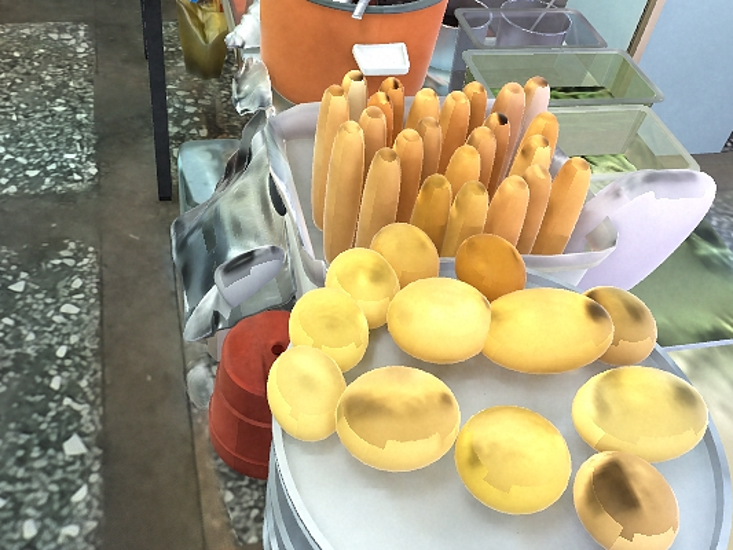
### What's the as-the-crow-flies distance from the point at [6, 91] to the plastic bag at [245, 274]?
Straight line: 2030 mm.

### Does the point at [512, 88] lie farther from the camera than the point at [699, 513]?
yep

### Give the depth of the point at [304, 151] relative to the camera.
Depth: 1134 mm.

### What is the true 3D distance from the point at [260, 169] to the point at [512, 88]?
Looks like 427 mm.

